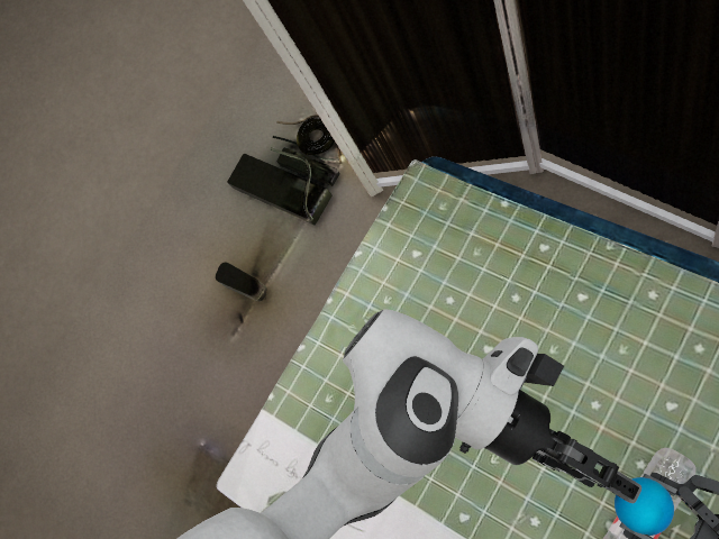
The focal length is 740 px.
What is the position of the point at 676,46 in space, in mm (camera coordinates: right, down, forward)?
(564, -396, 1318)

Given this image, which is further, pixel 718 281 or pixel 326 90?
pixel 326 90

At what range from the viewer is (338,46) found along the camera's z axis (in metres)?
1.649

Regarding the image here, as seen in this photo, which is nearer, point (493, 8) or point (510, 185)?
point (510, 185)

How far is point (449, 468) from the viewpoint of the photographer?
117.4cm

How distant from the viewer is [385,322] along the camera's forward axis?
76.7cm

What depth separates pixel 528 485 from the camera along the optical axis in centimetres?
112.8

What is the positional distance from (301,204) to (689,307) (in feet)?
4.427

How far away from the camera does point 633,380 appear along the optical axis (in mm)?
1136

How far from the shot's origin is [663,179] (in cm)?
175.3

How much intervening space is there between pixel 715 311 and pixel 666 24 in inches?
20.07

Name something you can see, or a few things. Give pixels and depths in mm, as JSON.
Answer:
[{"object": "black rounded block", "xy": [231, 274], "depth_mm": 2250}]

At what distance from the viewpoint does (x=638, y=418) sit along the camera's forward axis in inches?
43.83

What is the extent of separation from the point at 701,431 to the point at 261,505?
704 millimetres

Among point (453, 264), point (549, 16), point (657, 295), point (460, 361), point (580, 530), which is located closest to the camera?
point (460, 361)

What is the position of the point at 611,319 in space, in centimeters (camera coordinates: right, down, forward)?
(40.1, 7.9, 117.9)

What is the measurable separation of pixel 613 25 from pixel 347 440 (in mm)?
1011

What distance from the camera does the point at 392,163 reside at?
2.117m
